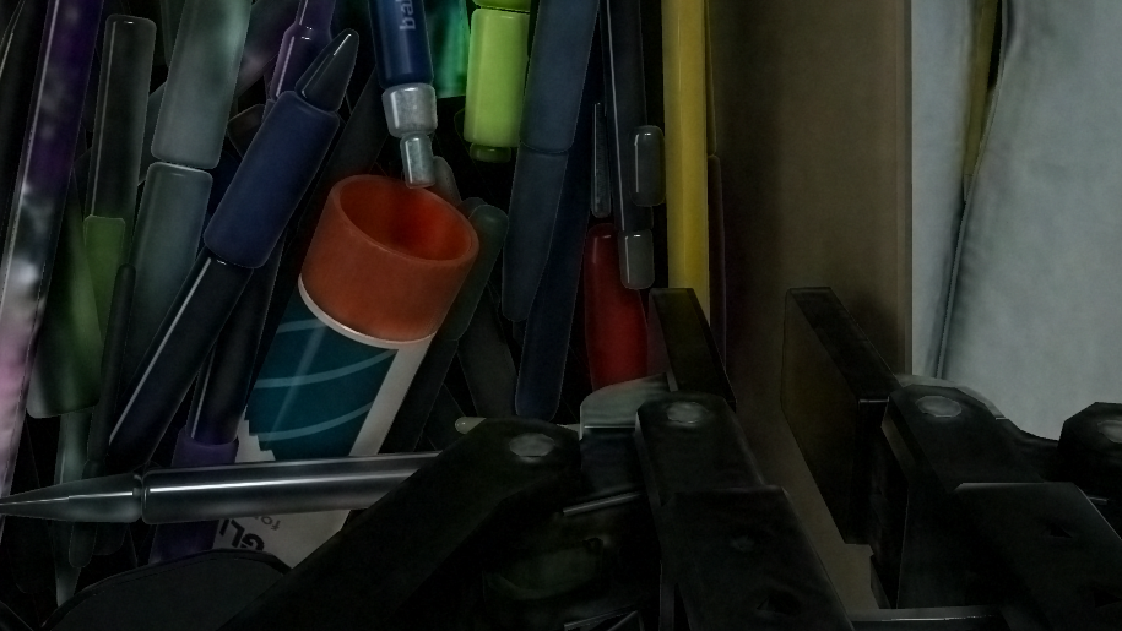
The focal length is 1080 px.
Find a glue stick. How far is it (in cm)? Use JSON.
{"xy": [374, 337], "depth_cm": 18.1}
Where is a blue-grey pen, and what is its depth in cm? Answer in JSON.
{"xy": [540, 166], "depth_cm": 19.0}
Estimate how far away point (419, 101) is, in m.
0.183
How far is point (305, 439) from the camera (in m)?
0.190
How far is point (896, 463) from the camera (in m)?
0.126
